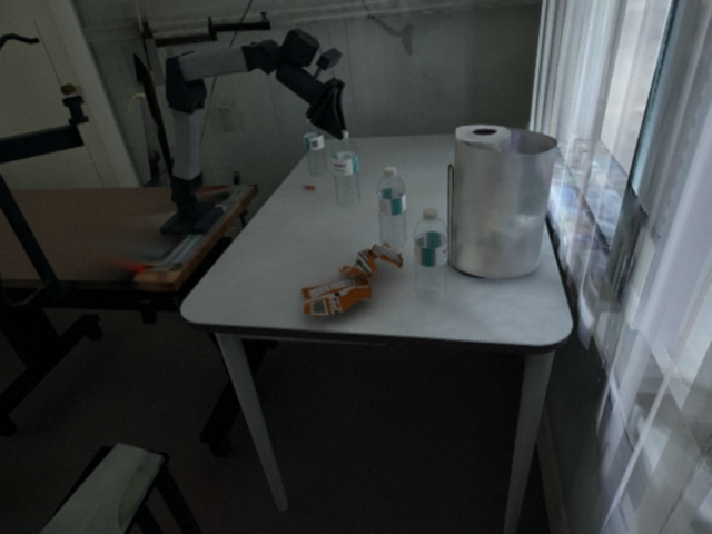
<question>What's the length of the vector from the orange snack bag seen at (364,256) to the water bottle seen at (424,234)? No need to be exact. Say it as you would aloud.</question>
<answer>eighteen centimetres</answer>
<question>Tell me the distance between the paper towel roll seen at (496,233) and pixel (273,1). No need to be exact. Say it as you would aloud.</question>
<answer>one hundred sixty-six centimetres</answer>
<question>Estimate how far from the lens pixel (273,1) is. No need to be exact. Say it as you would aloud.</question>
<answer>one hundred ninety-eight centimetres</answer>
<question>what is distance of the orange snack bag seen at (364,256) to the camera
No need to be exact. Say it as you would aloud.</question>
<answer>ninety-seven centimetres</answer>
